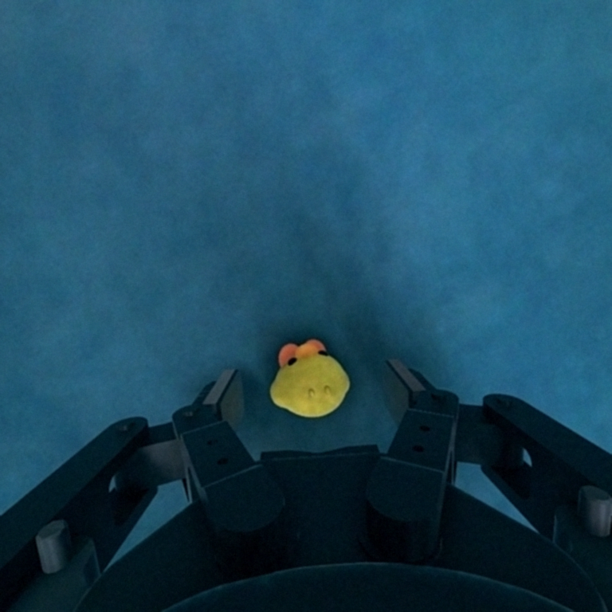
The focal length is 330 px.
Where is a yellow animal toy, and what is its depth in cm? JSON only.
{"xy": [303, 366], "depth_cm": 14.3}
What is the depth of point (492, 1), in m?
0.14
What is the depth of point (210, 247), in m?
0.16
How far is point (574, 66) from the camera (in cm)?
14.5
